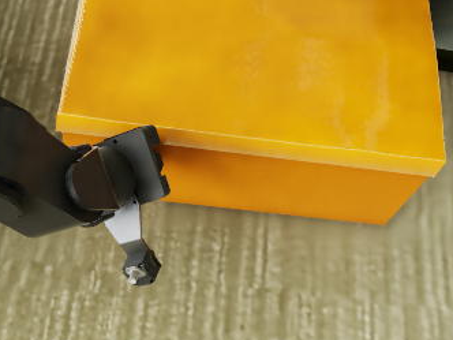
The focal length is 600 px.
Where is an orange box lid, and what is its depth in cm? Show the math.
Pixel: (318, 41)
Opposite edges: (73, 31), (437, 74)
Size in pixels = sqrt((437 - 73)^2 + (74 - 31)^2) = 367 px
Actual size: about 39.5 cm
Depth = focal length * actual size / size in pixels = 600 * 39.5 / 367 = 64.6 cm
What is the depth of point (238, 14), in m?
0.66
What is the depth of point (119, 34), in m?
0.63
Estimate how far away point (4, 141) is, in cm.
41.5
